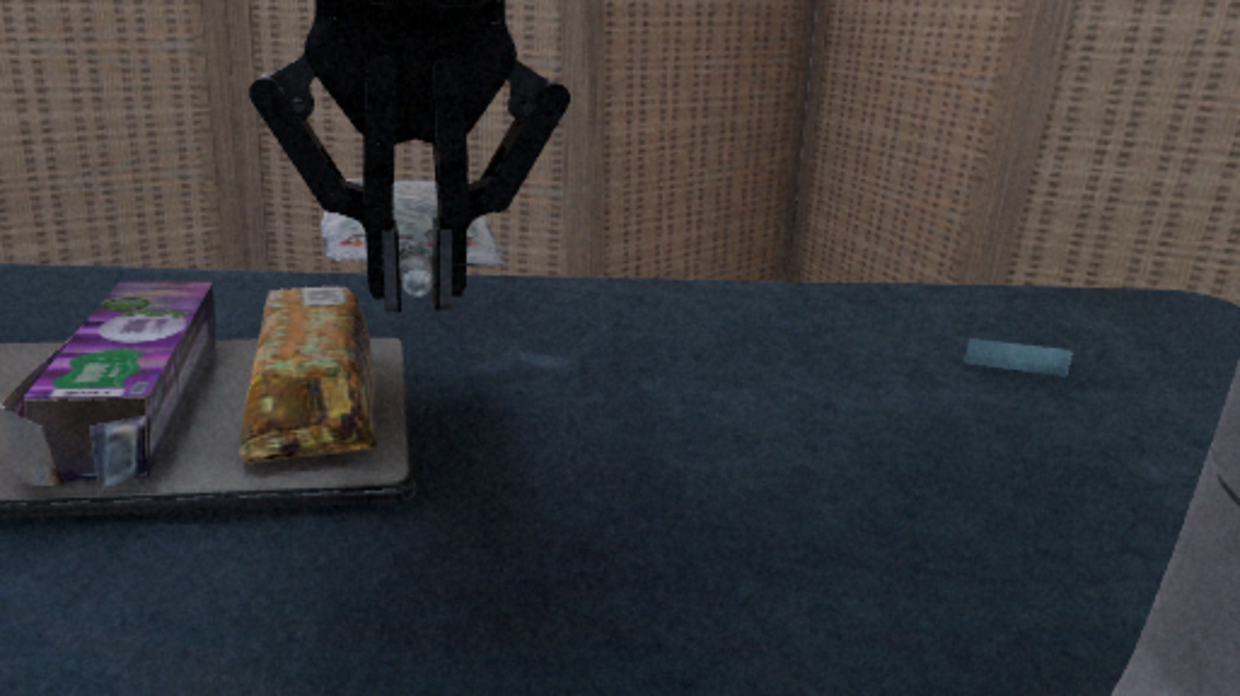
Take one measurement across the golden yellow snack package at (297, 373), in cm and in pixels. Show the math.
True size ~ 6.0 cm
Edges: (251, 377), (371, 369)
Size in pixels = sqrt((371 - 251)**2 + (377 - 369)**2) = 120 px
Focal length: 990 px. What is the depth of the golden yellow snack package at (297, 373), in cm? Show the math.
Depth = focal length * true size / size in pixels = 990 * 6.0 / 120 = 49.5 cm
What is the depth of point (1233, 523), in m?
0.159
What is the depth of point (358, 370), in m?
0.492
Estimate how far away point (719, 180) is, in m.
1.523
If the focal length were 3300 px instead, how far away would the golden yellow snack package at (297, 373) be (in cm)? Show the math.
Depth = focal length * true size / size in pixels = 3300 * 6.0 / 120 = 165.0 cm
